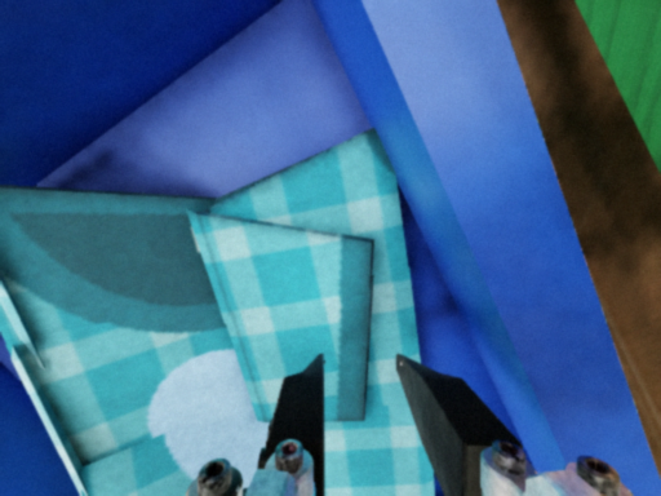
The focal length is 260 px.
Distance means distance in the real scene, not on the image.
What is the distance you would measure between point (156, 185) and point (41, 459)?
18.2 cm

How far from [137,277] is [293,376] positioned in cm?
8.2

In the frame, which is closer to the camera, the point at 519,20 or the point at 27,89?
the point at 27,89

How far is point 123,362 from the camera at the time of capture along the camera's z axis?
0.115 meters

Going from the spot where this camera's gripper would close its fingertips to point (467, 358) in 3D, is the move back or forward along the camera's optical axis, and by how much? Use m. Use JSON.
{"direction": "forward", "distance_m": 0.021}

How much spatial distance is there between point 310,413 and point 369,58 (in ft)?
0.292

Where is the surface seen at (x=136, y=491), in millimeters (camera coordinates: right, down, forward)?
(-88, 110, 119)

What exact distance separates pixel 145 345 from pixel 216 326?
29 millimetres

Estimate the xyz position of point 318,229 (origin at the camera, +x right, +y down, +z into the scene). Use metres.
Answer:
(-0.005, -0.008, 0.116)

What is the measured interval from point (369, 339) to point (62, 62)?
148mm

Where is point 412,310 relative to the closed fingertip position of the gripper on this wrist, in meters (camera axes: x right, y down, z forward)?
(0.026, -0.021, 0.009)

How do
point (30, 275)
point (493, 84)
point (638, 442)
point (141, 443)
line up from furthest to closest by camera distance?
point (141, 443) > point (30, 275) > point (638, 442) > point (493, 84)

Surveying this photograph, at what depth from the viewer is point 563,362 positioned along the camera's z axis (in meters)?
0.069

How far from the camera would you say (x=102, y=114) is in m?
0.108

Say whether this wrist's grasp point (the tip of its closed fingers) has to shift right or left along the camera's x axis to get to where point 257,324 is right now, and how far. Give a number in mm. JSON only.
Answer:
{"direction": "left", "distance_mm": 48}

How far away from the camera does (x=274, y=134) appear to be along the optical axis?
4.55 inches

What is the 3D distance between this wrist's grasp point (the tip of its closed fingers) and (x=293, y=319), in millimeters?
36

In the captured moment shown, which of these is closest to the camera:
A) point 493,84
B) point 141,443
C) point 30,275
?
point 493,84

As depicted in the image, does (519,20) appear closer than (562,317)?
No

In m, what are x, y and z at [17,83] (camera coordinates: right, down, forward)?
(-0.092, -0.048, 0.077)

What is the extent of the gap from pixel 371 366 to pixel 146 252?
0.116 metres

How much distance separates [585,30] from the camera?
102mm

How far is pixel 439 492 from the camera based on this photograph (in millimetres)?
165

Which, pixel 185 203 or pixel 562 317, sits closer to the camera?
pixel 562 317

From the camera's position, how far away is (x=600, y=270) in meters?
0.126

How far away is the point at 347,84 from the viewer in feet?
0.356

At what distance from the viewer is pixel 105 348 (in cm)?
11.1
